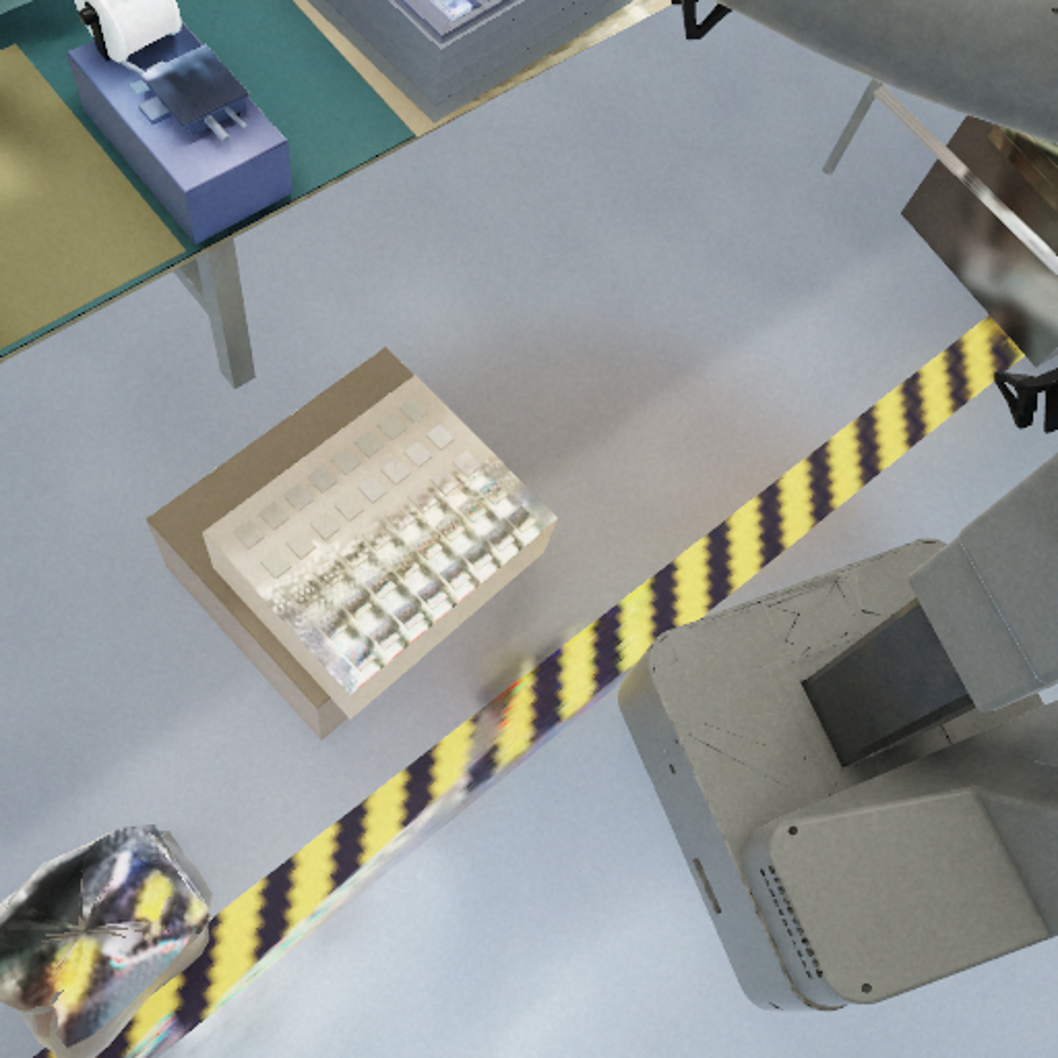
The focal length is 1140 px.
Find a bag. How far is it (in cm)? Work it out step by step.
Position in the image: (75, 949)
Endpoints: (38, 867), (155, 991)
Apparent size = √((155 − 38)² + (991 − 867)²) = 170 px
True size ≈ 21.6 cm
Depth = focal length × true size ÷ apparent size = 1140 × 21.6 ÷ 170 = 144.8 cm
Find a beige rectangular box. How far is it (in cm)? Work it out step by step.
Position in the image: (222, 552)
Endpoints: (270, 631), (485, 445)
Apparent size = √((485 − 270)² + (631 − 445)²) = 284 px
True size ≈ 36.6 cm
Depth = focal length × true size ÷ apparent size = 1140 × 36.6 ÷ 284 = 146.9 cm
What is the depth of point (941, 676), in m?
1.20
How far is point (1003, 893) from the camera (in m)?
1.21
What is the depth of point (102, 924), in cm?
136.9
